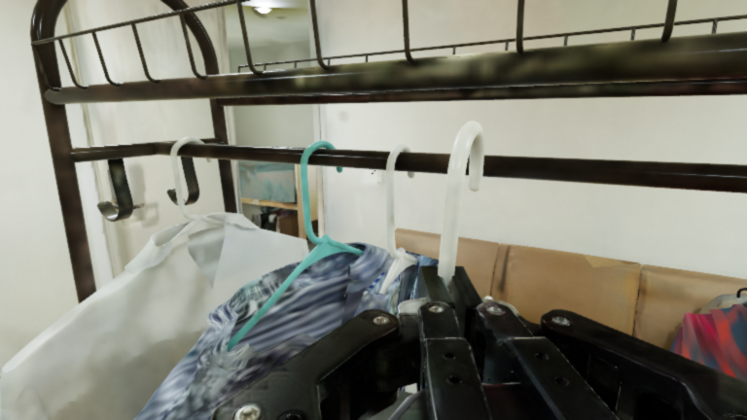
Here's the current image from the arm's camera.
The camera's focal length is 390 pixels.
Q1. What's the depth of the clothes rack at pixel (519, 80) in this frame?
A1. about 179 millimeters

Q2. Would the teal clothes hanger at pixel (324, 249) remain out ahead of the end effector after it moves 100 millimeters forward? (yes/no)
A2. yes

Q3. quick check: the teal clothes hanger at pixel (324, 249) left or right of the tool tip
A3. left

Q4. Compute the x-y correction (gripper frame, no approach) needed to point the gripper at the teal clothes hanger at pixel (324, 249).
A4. left 79 millimeters and down 63 millimeters

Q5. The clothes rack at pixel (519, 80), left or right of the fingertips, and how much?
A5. right 39 millimeters

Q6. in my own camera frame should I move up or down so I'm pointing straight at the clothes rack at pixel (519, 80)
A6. up

